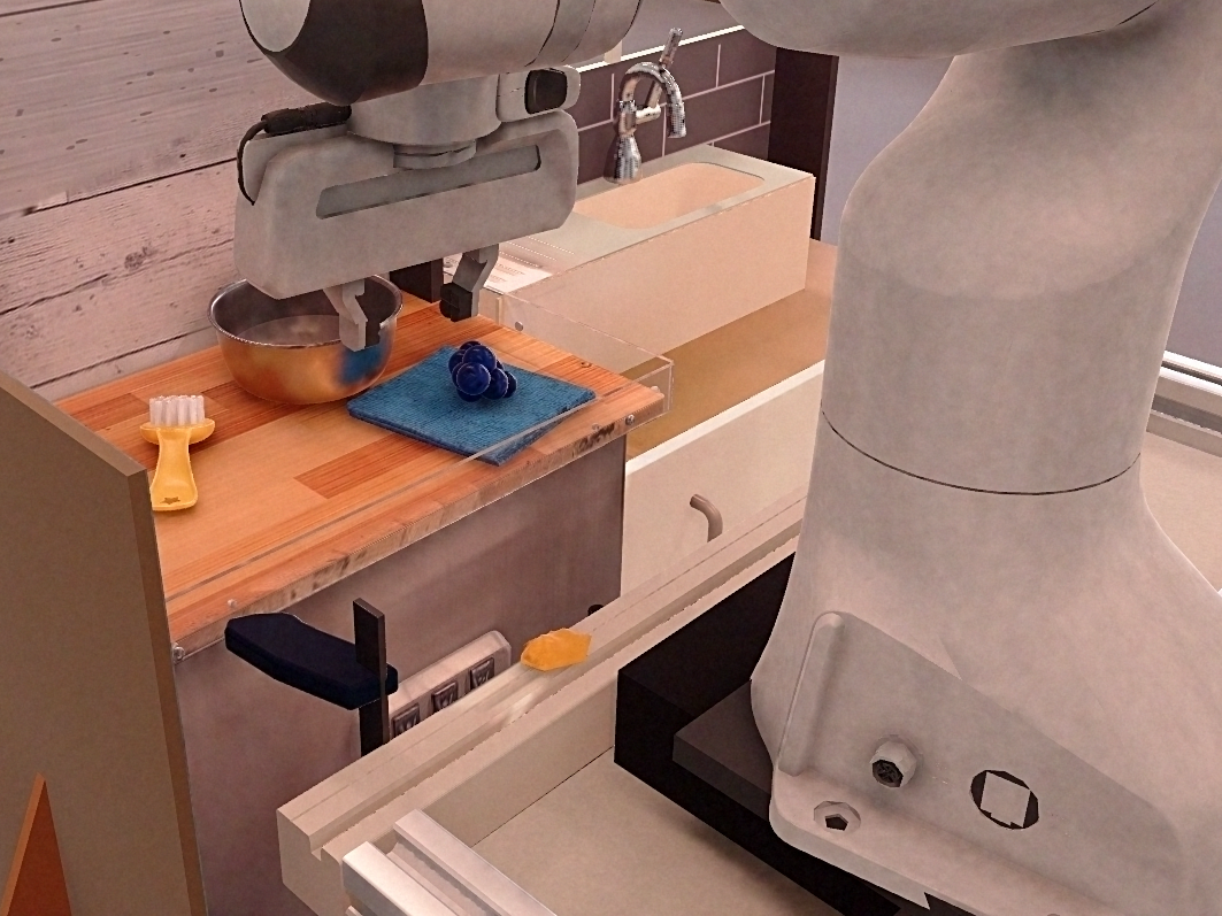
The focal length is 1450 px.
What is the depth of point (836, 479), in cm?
51.4
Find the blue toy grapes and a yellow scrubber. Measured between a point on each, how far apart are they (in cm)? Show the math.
Blue toy grapes: at (476, 378), depth: about 81.6 cm
Yellow scrubber: at (168, 415), depth: about 78.8 cm
Difference across the image: about 16.8 cm
Depth difference = 81.6 - 78.8 = 2.8 cm
Distance = sqrt(difference across the image^2 + depth difference^2) = sqrt(16.8^2 + 2.8^2) = 17.0 cm
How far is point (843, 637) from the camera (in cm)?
50.9
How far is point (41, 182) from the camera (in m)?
0.806
